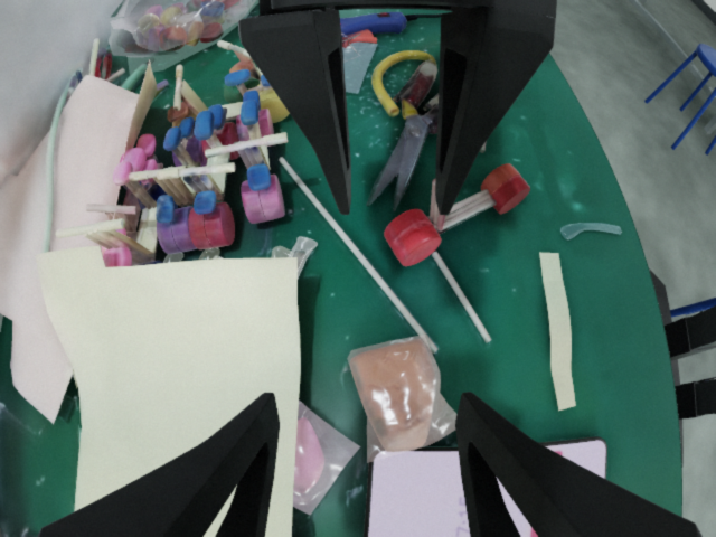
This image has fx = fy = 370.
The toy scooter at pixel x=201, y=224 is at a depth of 9.5 in.
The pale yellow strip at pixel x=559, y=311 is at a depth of 9.3 in.
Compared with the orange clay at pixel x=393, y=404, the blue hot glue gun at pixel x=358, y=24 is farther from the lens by 5.5 in.
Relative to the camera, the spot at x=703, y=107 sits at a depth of 39.4 in.
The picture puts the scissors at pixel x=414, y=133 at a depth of 11.4 in.
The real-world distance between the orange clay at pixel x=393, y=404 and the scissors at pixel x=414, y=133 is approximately 8.2 in.
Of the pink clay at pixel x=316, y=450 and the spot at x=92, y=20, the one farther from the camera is the spot at x=92, y=20.
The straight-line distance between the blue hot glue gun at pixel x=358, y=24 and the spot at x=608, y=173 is 11.7 in.
